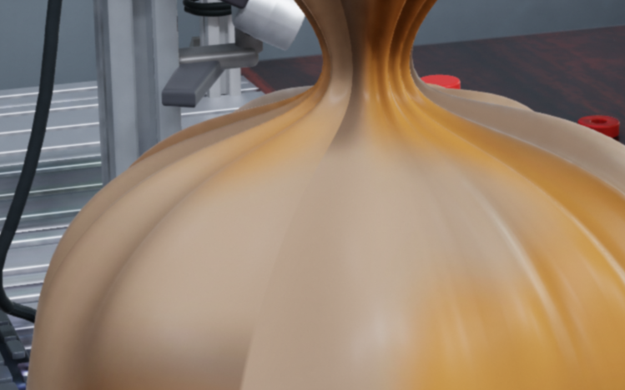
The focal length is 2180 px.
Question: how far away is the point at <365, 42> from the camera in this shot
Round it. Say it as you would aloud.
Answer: Fifty-four centimetres

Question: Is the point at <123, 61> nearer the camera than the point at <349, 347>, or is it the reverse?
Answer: The point at <349, 347>

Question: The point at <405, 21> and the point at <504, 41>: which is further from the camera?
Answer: The point at <504, 41>

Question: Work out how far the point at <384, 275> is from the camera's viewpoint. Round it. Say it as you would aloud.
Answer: Fifty centimetres

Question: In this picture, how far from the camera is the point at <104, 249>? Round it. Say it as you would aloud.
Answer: Fifty-three centimetres

